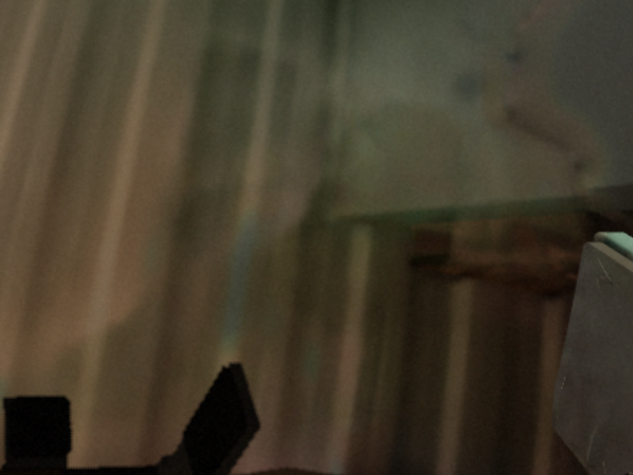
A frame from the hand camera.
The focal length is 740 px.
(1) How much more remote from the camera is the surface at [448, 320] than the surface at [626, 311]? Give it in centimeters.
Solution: 10.0
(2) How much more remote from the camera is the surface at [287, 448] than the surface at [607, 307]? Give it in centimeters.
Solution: 7.6
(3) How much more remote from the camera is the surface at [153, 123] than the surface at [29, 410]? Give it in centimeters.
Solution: 2.4
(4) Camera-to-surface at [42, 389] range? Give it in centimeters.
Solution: 13.6
